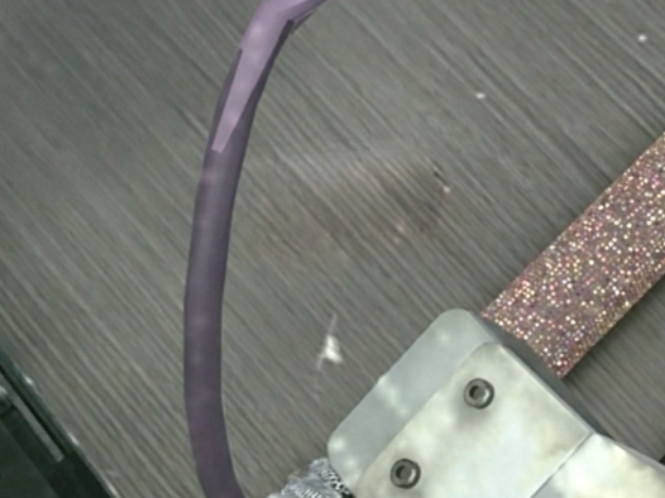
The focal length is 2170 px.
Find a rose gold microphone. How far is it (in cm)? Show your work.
Pixel: (558, 315)
Endpoints: (582, 213), (654, 284)
Size in pixels = √((654 − 582)² + (284 − 213)²) = 101 px
True size ≈ 3.9 cm
Depth = focal length × true size ÷ size in pixels = 2170 × 3.9 ÷ 101 = 83.8 cm
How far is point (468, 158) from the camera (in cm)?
88.8
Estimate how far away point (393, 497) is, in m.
0.413
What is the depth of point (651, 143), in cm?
88.7
